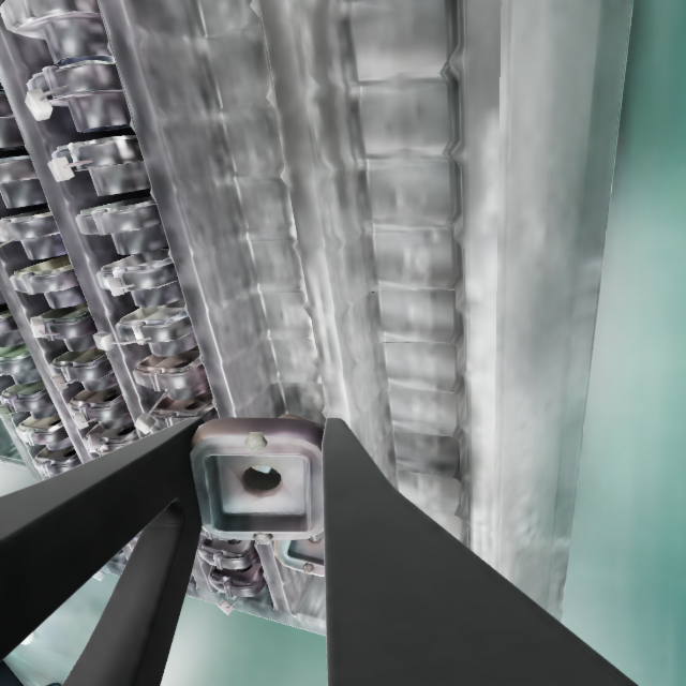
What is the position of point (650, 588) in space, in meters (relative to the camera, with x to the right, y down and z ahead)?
(0.112, 0.089, 0.158)

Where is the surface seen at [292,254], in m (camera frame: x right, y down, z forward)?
(-0.014, -0.024, 0.117)

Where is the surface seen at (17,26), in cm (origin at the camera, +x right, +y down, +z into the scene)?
(-6.8, -6.6, 9.1)

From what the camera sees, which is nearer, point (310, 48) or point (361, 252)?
point (310, 48)

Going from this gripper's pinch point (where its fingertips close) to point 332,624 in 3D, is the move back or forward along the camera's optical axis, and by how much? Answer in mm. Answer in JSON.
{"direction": "back", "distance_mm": 57}

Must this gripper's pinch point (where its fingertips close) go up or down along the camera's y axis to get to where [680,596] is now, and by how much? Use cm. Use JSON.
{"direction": "down", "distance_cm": 7.1}

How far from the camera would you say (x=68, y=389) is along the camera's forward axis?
148mm

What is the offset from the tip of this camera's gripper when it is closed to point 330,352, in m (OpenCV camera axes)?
(0.011, -0.018, 0.021)

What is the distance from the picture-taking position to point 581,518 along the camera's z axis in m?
0.155

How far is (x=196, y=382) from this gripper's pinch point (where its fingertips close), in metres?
0.050

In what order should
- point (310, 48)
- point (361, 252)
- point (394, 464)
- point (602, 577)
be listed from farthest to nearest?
point (602, 577) → point (394, 464) → point (361, 252) → point (310, 48)

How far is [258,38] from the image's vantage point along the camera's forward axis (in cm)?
9.6

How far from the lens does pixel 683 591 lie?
154 millimetres

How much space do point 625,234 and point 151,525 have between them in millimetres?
127

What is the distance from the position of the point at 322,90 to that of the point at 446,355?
2.66 inches

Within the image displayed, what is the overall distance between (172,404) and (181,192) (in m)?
0.069

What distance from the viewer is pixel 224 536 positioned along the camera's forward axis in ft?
0.260

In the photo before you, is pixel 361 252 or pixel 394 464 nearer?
pixel 361 252

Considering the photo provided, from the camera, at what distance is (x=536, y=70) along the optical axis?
0.071 metres

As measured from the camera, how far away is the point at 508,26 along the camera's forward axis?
0.219ft

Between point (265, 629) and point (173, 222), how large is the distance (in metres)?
0.259

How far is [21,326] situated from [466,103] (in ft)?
0.472

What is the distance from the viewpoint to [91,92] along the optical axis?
0.309 feet

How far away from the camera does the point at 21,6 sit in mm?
87

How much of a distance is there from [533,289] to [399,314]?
36 millimetres

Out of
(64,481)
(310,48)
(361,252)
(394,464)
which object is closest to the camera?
(64,481)

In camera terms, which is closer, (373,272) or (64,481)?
(64,481)
